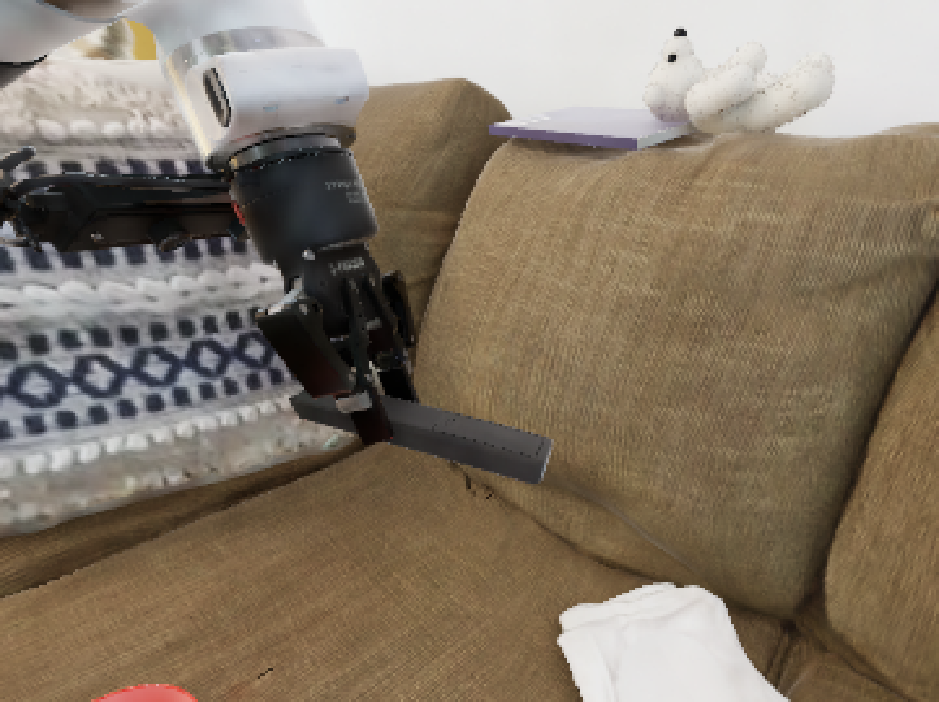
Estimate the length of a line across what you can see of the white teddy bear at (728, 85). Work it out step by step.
True size ≈ 17.3 cm
Endpoints: (650, 71), (821, 103)
Apparent size = √((821 − 650)² + (103 − 71)²) = 174 px
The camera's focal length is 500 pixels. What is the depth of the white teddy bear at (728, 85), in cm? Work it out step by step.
Depth = focal length × true size / apparent size = 500 × 17.3 / 174 = 49.7 cm
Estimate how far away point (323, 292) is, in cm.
29.4
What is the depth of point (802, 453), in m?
0.42
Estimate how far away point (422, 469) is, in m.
0.59
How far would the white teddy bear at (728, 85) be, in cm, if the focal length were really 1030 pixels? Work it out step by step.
Depth = focal length × true size / apparent size = 1030 × 17.3 / 174 = 102.4 cm
